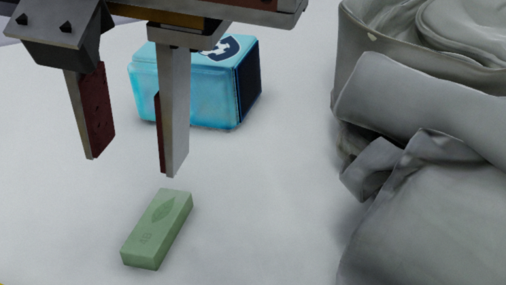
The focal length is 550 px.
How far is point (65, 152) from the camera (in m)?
0.38
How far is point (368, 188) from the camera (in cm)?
28.3
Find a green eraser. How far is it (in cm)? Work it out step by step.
Position in the image: (167, 209)
Edges: (140, 218), (175, 238)
Size in the image = sqrt((175 - 140)**2 + (238 - 218)**2) = 40 px
Real size ~ 2.3 cm
Distance from the camera = focal length * real size / size in the image = 550 * 2.3 / 40 = 31.6 cm
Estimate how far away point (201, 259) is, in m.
0.30
